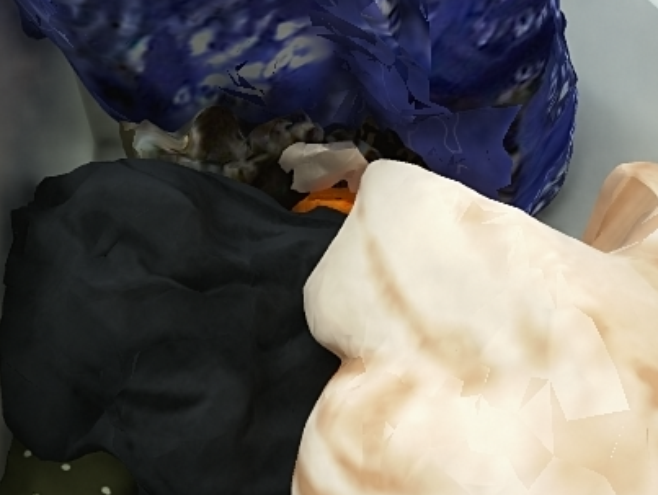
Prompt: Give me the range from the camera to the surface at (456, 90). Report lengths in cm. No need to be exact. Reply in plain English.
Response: Measured from the camera, the surface at (456, 90) is 20 centimeters away.

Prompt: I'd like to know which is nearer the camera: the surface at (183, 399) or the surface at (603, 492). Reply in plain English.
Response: In this photo, of the surface at (183, 399) and the surface at (603, 492), the one closer to the camera is the surface at (603, 492).

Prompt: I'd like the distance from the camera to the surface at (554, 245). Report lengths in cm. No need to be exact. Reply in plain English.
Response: Measured from the camera, the surface at (554, 245) is 12 centimeters away.

